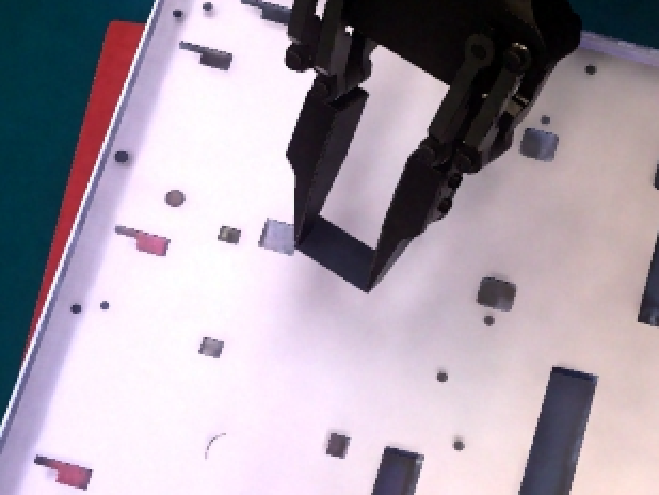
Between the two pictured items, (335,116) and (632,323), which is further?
(632,323)

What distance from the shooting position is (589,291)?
1024 millimetres

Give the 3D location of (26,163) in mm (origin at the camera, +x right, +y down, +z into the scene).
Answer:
(-121, -34, 1147)

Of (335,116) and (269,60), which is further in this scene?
(269,60)

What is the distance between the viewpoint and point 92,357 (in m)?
1.006

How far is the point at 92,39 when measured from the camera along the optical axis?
1177 millimetres

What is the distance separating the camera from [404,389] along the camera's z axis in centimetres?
100.1

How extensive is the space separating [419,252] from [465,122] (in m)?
0.102

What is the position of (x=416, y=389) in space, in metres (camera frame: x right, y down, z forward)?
(0.031, 0.049, 1.001)

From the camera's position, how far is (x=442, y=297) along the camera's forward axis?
3.347 ft

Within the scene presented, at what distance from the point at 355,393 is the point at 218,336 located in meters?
0.053

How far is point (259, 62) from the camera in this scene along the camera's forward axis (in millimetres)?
1070

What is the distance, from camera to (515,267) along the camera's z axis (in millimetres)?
1027

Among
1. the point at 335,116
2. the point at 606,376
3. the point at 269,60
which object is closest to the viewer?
the point at 335,116

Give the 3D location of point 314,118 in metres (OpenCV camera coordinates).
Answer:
(-0.005, -0.043, 0.948)

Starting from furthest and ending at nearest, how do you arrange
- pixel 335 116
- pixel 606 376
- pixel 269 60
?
pixel 269 60 > pixel 606 376 > pixel 335 116

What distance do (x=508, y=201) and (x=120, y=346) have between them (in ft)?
0.497

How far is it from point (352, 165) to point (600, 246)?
9.5 cm

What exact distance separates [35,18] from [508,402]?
0.300m

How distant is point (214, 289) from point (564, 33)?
0.185 metres

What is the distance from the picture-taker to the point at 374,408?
3.271ft

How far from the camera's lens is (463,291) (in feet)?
3.352
